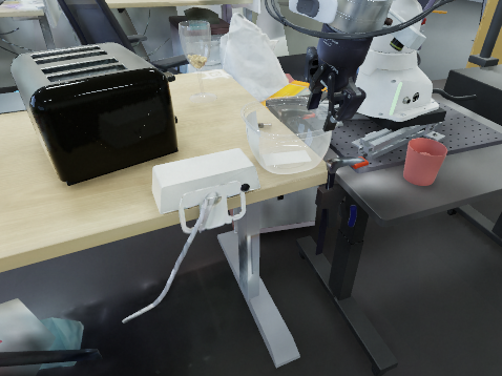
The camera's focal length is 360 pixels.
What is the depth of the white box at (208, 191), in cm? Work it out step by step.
True size ≈ 18.8 cm
Edges: (156, 203), (259, 181)
Apparent size = √((259 − 156)² + (203 − 181)²) = 105 px
Distance = focal length × true size ÷ apparent size = 360 × 18.8 ÷ 105 = 64.5 cm
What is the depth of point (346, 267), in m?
1.156
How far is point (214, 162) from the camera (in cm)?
65.6
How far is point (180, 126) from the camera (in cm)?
89.7
